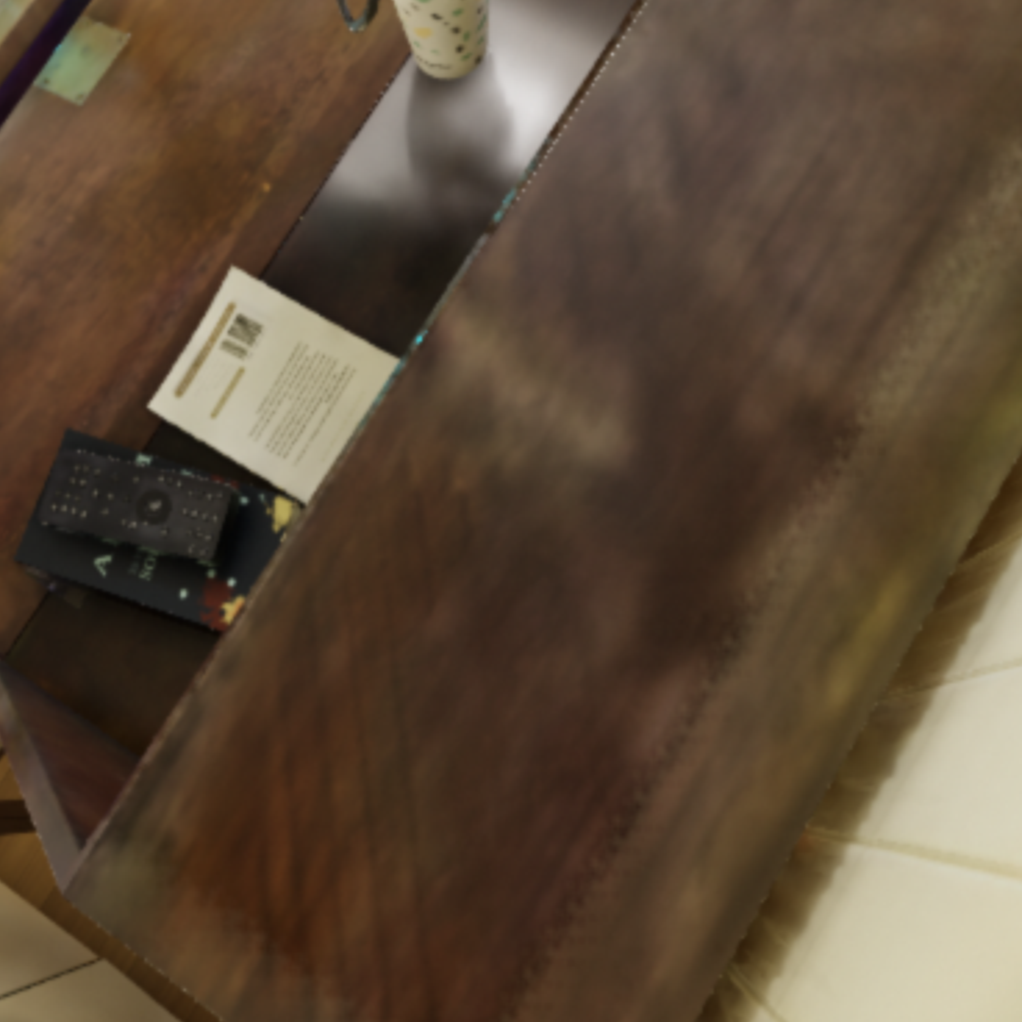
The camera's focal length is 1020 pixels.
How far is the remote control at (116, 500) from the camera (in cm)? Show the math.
Real span: about 14.4 cm
Edge pixels: (47, 484), (232, 528)
Span in pixels = sqrt((232 - 47)^2 + (528 - 484)^2) = 190 px
Distance = focal length * real span / span in pixels = 1020 * 14.4 / 190 = 77.3 cm
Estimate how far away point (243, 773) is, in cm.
47.9
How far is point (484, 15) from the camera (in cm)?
77.7
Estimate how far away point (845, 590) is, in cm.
45.6
